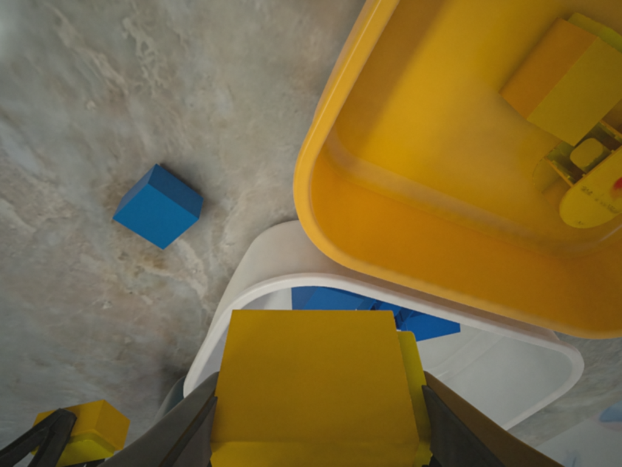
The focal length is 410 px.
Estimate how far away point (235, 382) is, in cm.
8.3
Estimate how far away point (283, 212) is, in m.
0.253
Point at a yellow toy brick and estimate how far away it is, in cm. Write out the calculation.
Position in the image: (553, 70)
Edges: (533, 46), (612, 108)
Size in the image = √((612 − 533)² + (108 − 46)²) = 100 px
Physical size ≈ 4.4 cm
Depth = focal length × physical size ÷ size in the image = 410 × 4.4 ÷ 100 = 18.0 cm
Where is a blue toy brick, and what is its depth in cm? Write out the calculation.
Position in the image: (160, 206)
Edges: (131, 188), (187, 229)
Size in the image = √((187 − 131)² + (229 − 188)²) = 69 px
Physical size ≈ 3.7 cm
Depth = focal length × physical size ÷ size in the image = 410 × 3.7 ÷ 69 = 22.0 cm
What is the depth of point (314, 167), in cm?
19.7
